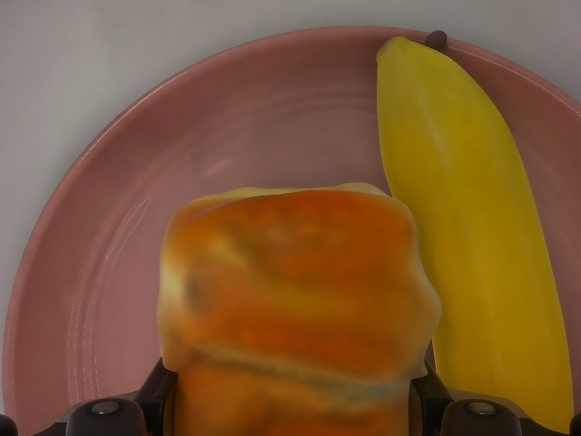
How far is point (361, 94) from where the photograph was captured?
17.3 cm

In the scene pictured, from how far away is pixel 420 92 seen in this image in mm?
145

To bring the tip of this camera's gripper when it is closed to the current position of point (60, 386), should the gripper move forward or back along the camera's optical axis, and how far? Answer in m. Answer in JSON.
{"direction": "forward", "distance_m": 0.033}

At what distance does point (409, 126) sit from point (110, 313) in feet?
0.356

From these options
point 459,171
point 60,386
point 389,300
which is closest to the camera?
point 389,300

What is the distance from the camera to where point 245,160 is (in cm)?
18.1

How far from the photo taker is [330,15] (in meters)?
0.182

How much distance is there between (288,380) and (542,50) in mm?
137

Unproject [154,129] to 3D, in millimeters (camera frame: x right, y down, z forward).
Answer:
(-38, -25, 164)

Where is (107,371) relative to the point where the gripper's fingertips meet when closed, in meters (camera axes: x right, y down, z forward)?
(-0.059, 0.009, 0.042)

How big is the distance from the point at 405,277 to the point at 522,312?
56 mm

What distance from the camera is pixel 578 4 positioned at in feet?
0.601

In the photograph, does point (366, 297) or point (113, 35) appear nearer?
point (366, 297)

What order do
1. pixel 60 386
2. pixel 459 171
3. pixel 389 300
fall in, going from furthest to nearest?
pixel 60 386, pixel 459 171, pixel 389 300

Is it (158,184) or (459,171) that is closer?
(459,171)

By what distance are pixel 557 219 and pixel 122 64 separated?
5.68 inches

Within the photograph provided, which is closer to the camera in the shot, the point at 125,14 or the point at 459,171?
the point at 459,171

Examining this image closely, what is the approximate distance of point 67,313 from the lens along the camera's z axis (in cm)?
17.5

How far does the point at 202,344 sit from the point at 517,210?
0.279 feet

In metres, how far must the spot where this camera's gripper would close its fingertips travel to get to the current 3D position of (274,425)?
0.031

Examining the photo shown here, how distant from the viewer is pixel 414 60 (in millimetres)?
147

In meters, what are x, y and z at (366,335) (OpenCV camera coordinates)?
(0.014, 0.022, 0.107)

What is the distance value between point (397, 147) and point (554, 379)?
74 millimetres

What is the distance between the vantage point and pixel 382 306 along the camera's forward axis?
0.108 m

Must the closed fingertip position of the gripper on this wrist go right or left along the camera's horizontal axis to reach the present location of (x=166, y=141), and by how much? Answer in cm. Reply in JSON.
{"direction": "left", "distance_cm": 3.7}

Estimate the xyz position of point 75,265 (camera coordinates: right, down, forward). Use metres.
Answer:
(-0.064, 0.014, 0.172)

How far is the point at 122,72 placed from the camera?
0.183 metres
